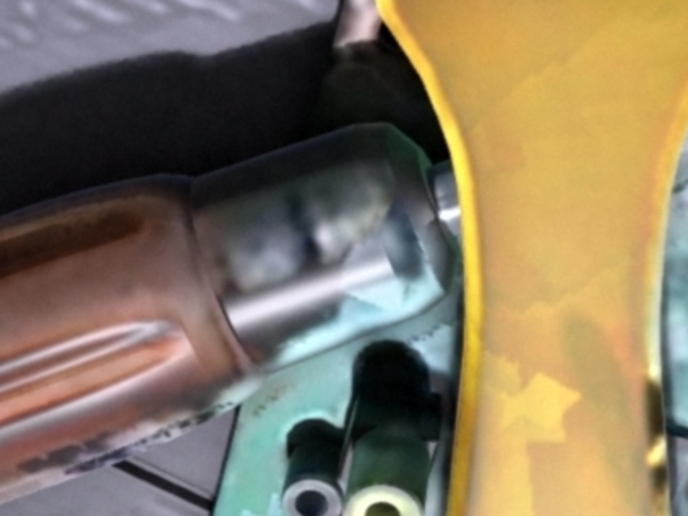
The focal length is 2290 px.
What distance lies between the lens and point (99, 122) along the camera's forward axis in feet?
0.77

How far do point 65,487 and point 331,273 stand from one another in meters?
0.06

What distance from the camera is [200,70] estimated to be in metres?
0.23

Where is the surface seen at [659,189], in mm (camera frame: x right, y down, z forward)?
(28, -6, 206)

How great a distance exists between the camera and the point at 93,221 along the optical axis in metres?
0.22

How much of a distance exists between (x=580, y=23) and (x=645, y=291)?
0.085 feet

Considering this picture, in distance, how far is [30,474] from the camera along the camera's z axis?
0.725ft

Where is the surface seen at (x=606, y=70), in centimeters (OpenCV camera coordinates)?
(2.3, -1.7, 20.2)

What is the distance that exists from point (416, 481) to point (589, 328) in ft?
0.09

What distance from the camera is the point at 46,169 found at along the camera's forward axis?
0.775 feet

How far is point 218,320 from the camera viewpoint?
0.702 feet

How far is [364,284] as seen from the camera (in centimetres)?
21.3

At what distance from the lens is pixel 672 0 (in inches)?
7.87

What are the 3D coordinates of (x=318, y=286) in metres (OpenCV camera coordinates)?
(-0.002, 0.003, 0.213)

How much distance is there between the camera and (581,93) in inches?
8.00
